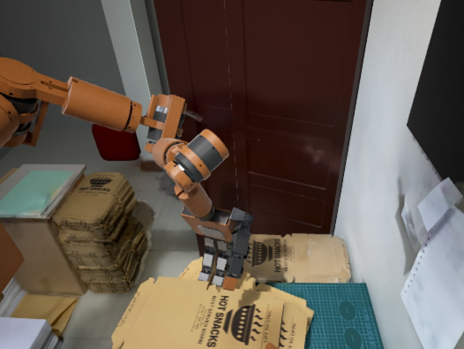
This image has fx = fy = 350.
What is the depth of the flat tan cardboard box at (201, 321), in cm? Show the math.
Physical span ~ 38.5 cm
Edge pixels: (124, 312), (279, 331)
Span in pixels = sqrt((279 - 124)**2 + (331 - 312)**2) = 156 px
Distance from the camera = focal length * physical span / span in pixels = 350 * 38.5 / 156 = 86.4 cm
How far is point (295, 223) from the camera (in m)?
1.600
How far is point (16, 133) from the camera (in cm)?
74.3
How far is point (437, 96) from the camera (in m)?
0.564
